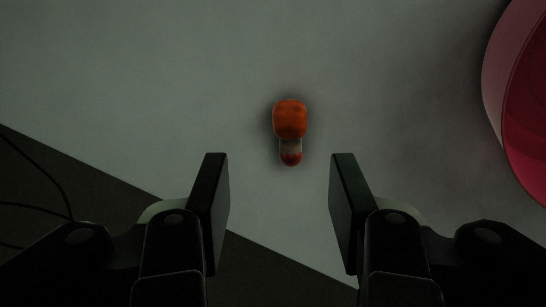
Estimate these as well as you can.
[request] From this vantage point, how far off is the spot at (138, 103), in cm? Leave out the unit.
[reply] 20.3
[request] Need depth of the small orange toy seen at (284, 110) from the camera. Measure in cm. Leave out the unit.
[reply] 18.1
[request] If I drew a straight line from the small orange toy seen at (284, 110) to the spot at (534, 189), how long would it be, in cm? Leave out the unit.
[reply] 11.1
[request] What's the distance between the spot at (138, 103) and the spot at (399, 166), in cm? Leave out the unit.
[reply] 14.2
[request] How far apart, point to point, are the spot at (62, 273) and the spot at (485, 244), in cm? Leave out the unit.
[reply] 8.3
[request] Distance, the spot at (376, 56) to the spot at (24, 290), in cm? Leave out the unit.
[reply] 16.2
